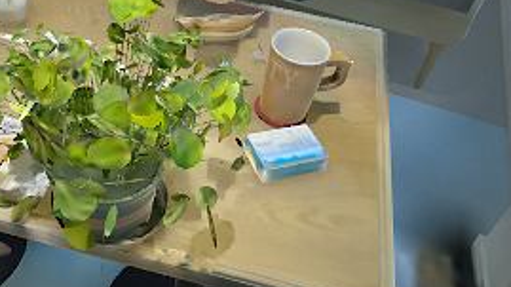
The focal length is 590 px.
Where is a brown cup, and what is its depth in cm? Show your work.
Position in the image: (285, 92)
Endpoints: (293, 123), (315, 34)
Size in the image = sqrt((315 - 293)^2 + (123 - 34)^2) = 92 px
Real size ≈ 14.1 cm
Distance = focal length * real size / size in the image = 590 * 14.1 / 92 = 90.4 cm
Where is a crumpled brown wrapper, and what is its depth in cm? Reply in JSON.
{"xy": [223, 25], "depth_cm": 104.9}
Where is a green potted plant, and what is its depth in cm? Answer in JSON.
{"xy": [95, 185], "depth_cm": 60.7}
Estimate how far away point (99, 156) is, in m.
0.55
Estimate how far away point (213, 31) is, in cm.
106.1
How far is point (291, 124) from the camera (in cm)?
93.5
